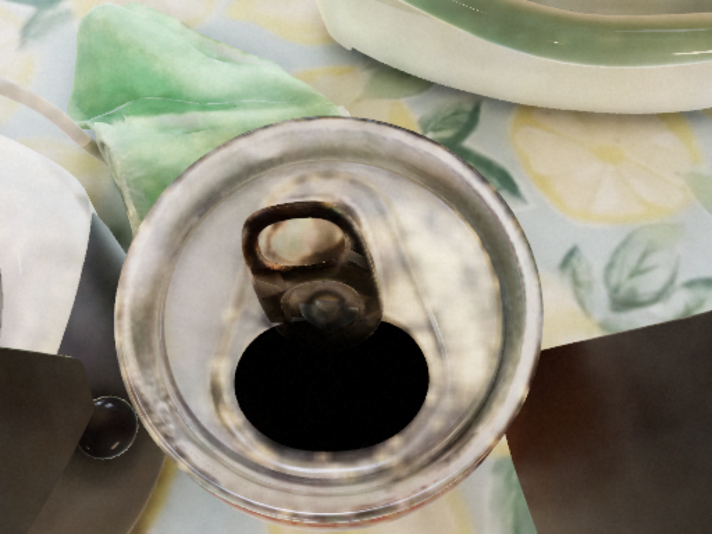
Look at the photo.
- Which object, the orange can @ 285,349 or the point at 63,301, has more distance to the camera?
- The point at 63,301.
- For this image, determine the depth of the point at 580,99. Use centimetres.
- 26.1 cm.
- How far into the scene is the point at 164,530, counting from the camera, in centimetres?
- 21.6 cm.
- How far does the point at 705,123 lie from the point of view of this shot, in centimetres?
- 27.1 cm.
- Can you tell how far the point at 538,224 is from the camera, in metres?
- 0.255 m.
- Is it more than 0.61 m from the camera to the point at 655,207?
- No.
